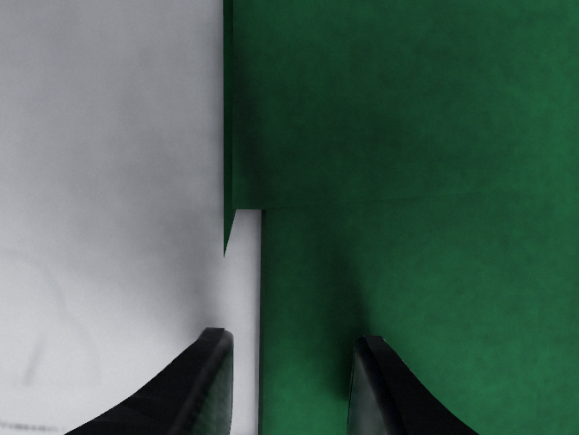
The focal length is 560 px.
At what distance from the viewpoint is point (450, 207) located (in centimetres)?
12.5

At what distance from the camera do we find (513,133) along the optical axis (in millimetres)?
123

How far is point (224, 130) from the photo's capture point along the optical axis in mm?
128

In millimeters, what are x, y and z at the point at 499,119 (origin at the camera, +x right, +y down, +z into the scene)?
(47, -22, 122)

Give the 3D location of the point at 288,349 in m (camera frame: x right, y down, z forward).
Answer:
(0.000, 0.030, 0.129)

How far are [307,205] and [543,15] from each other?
6.6cm

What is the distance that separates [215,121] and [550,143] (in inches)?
3.00

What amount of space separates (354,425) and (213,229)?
0.054m

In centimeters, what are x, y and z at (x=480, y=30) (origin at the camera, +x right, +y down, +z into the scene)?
(4.2, -4.1, 12.0)

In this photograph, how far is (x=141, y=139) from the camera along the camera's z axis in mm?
132

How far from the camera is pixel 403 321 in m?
0.127

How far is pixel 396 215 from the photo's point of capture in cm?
12.5

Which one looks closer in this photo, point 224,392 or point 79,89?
point 224,392

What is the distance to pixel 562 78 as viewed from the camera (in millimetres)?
121

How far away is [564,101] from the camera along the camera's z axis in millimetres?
122

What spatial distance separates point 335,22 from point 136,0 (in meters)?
0.046

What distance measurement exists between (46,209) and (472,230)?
3.94 inches

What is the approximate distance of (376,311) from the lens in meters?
0.127

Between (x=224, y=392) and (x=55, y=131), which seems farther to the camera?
(x=55, y=131)

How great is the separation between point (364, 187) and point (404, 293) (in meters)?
0.026
